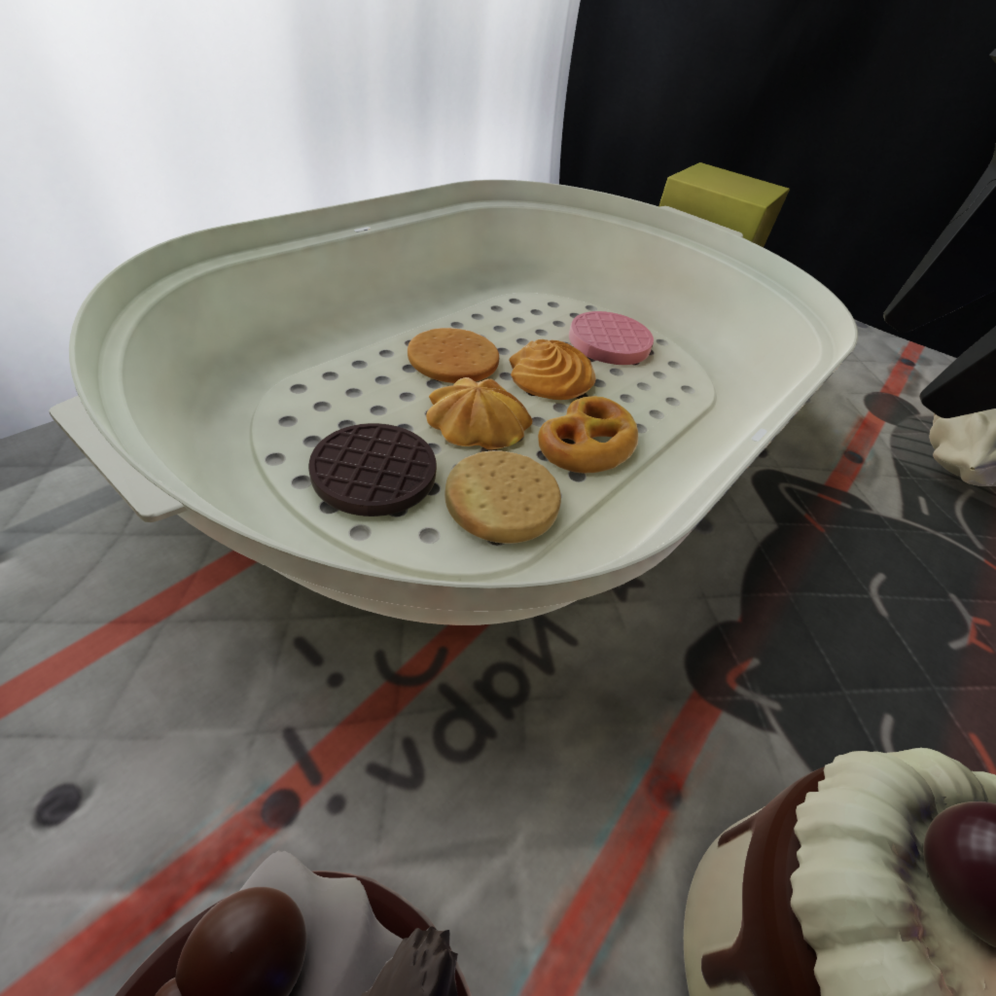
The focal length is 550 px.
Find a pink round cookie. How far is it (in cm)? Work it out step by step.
Pixel: (623, 351)
Opposite edges: (570, 327), (651, 348)
Apparent size = sqrt((651 - 570)^2 + (348 - 327)^2) = 84 px
Actual size ≈ 4.3 cm
Depth = focal length * actual size / apparent size = 550 * 4.3 / 84 = 28.2 cm
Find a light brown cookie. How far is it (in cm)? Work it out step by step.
Pixel: (512, 503)
Opposite edges: (445, 485), (560, 508)
Apparent size = sqrt((560 - 445)^2 + (508 - 485)^2) = 117 px
Actual size ≈ 4.1 cm
Depth = focal length * actual size / apparent size = 550 * 4.1 / 117 = 19.3 cm
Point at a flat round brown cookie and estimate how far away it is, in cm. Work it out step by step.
Pixel: (475, 355)
Opposite edges: (407, 355), (498, 355)
Apparent size = 498 - 407 = 91 px
Actual size ≈ 4.3 cm
Depth = focal length * actual size / apparent size = 550 * 4.3 / 91 = 26.0 cm
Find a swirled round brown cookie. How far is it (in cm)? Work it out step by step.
Pixel: (571, 379)
Opposite edges: (512, 369), (594, 369)
Apparent size = 594 - 512 = 82 px
Actual size ≈ 3.8 cm
Depth = focal length * actual size / apparent size = 550 * 3.8 / 82 = 25.5 cm
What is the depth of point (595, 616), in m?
0.177
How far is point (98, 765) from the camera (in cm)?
13.0
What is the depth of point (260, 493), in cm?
19.2
